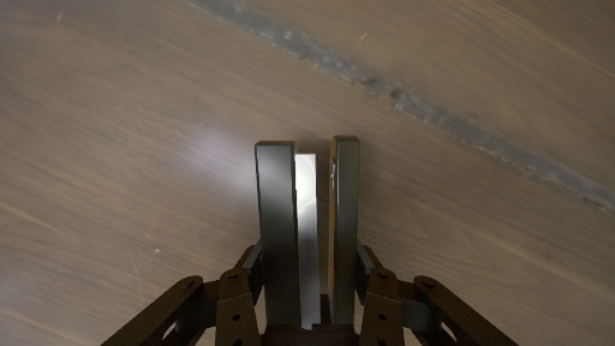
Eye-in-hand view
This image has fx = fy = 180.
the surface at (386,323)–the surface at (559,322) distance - 0.286 m.
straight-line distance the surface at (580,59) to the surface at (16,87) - 0.489 m.
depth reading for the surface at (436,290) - 0.079 m.
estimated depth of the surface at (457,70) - 0.158 m.
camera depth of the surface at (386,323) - 0.058 m.
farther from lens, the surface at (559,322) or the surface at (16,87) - The surface at (559,322).
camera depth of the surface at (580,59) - 0.157 m.
